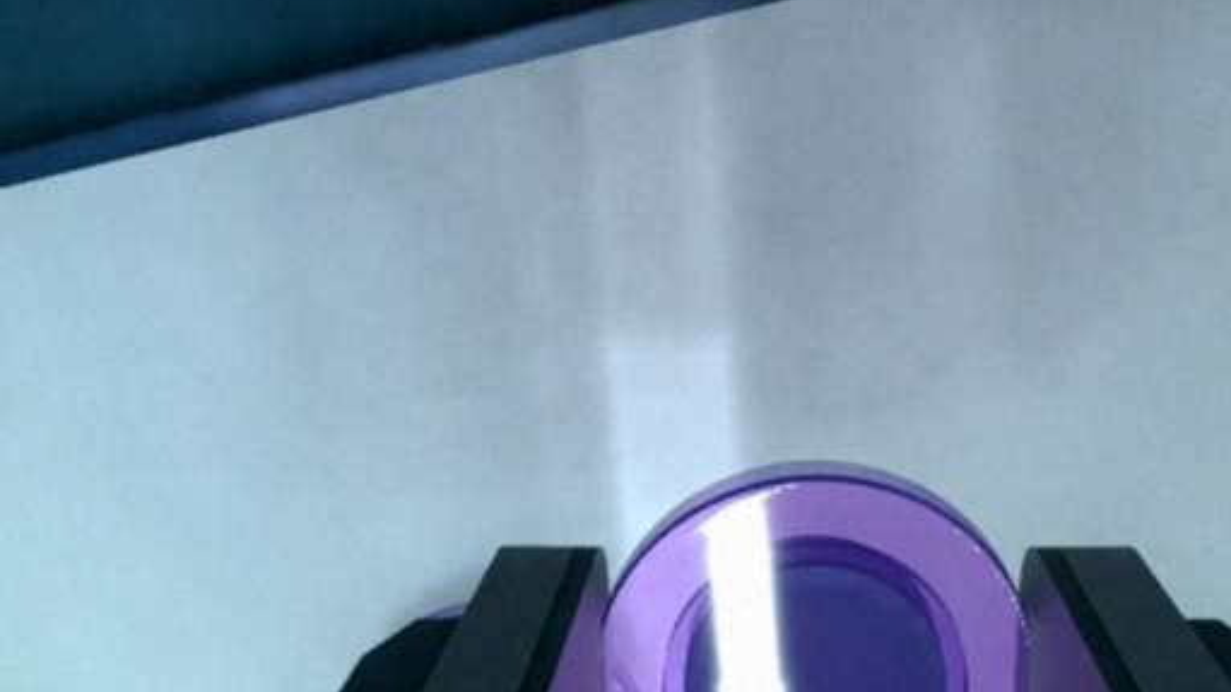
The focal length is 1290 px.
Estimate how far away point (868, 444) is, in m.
0.129
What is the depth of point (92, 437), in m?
0.129
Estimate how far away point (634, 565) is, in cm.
8.5
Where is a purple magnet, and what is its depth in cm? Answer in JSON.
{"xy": [767, 673], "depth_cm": 8.6}
